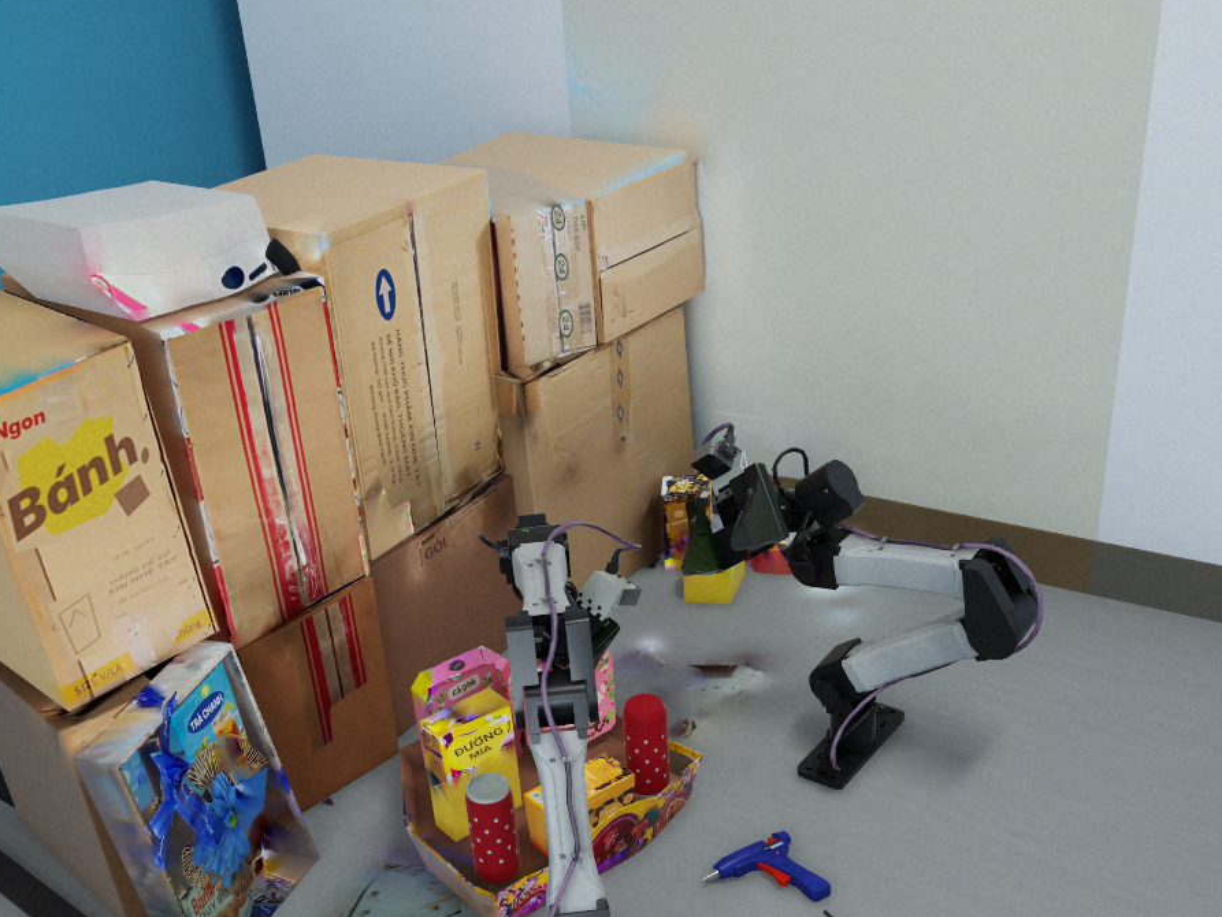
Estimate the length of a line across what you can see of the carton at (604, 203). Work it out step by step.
Physical size ≈ 37.0 cm
Edges: (545, 135), (687, 299)
Apparent size = √((687 − 545)² + (299 − 135)²) = 217 px
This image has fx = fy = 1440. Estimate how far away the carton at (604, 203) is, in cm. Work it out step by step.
Distance from the camera = focal length × physical size / apparent size = 1440 × 37.0 / 217 = 245.5 cm
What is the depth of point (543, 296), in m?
2.132
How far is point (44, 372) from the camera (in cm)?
151.6
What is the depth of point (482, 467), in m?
2.171
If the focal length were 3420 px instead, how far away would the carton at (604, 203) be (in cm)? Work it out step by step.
Distance from the camera = focal length × physical size / apparent size = 3420 × 37.0 / 217 = 583.1 cm
